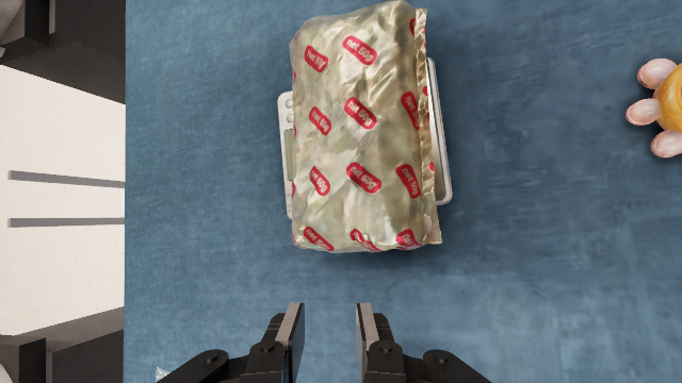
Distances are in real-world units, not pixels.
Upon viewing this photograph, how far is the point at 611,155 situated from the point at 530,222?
2.37 inches

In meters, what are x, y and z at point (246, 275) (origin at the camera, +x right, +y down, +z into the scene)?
(-0.079, 0.070, 0.286)

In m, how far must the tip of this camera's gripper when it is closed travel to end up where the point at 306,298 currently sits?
0.109

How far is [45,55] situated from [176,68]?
264 mm

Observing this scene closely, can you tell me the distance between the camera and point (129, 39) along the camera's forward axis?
0.352 meters

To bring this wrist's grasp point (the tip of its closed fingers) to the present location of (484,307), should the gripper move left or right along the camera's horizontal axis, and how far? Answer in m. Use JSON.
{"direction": "right", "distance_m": 0.099}

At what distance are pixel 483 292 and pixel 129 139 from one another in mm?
348

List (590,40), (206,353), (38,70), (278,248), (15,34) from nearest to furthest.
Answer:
(206,353) < (590,40) < (278,248) < (15,34) < (38,70)

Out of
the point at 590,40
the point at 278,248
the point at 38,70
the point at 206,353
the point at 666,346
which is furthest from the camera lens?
the point at 38,70

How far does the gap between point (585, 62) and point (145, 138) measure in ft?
1.201

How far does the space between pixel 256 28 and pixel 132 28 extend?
15.1cm

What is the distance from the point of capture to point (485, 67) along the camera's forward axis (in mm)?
233

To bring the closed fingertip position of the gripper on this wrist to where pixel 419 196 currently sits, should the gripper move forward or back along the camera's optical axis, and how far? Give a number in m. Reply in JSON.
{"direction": "forward", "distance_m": 0.040}

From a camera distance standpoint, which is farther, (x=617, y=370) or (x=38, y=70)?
(x=38, y=70)

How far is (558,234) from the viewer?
0.212m

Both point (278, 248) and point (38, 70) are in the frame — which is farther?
point (38, 70)

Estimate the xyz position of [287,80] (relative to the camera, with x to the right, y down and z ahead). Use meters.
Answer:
(-0.045, -0.093, 0.285)

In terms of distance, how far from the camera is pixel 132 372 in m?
0.322

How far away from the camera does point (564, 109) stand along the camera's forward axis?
215mm

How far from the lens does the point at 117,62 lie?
18.72 inches

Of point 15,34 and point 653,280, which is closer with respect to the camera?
point 653,280

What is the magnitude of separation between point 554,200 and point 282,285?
20.2 cm

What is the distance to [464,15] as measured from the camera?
24.0 centimetres

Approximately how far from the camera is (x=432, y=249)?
237 mm

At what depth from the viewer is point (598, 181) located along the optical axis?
207 mm

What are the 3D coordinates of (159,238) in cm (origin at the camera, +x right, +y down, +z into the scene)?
(-17.0, 4.5, 32.1)

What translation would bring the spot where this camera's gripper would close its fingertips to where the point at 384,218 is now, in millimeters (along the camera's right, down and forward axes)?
(30, -49, 34)
